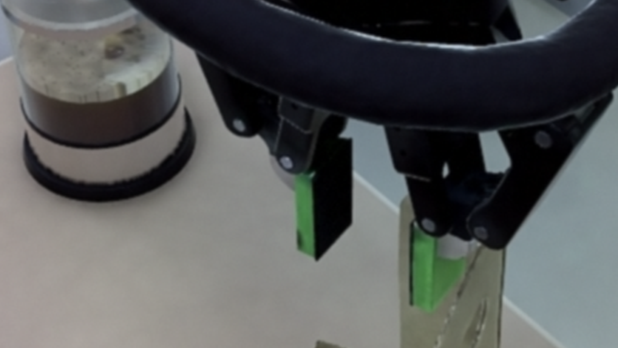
Query: Estimate depth: the french press seen at 122,116. Use m.
Result: 0.81
Query: How much distance lies between the spot at pixel 360,172 and the french press seen at 122,116, point to point? Use m.
Result: 1.36
Query: Estimate the distance between the camera and the spot at pixel 553,115. Use m.
Result: 0.29
Query: Calculate the distance from the spot at pixel 597,324 to the spot at pixel 149,254. Use m.
Result: 1.23
Query: From the camera, how far is the spot at pixel 360,172? Use m.
Result: 2.16
Query: 3 m — is the spot at pixel 560,212 closer than that to the camera? Yes or no?
Result: yes
Query: Give me the depth of the spot at pixel 597,324. Use m.
Result: 1.93
